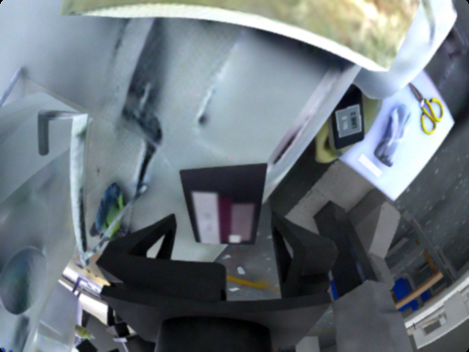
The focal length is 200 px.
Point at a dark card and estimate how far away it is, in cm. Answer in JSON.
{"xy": [228, 204], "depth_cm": 17.6}
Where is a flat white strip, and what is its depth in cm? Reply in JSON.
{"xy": [371, 164], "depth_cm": 43.1}
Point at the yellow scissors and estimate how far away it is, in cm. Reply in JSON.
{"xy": [418, 97], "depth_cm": 31.8}
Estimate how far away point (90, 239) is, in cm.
23.5
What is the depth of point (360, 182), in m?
0.78
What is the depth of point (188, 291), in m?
0.07
